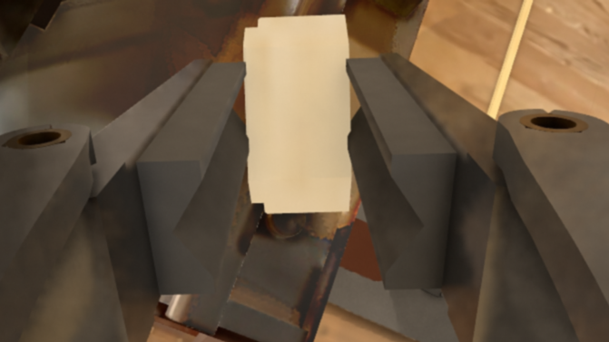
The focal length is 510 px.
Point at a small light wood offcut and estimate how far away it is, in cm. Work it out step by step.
Pixel: (281, 64)
Edges: (295, 16), (300, 212)
Apparent span = √((300 - 295)² + (212 - 16)²) = 196 px
Actual span ≈ 4.7 cm
Distance from the camera = focal length × actual span / apparent span = 510 × 4.7 / 196 = 12.2 cm
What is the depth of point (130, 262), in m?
0.057
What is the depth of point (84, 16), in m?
0.186
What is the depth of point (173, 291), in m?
0.068
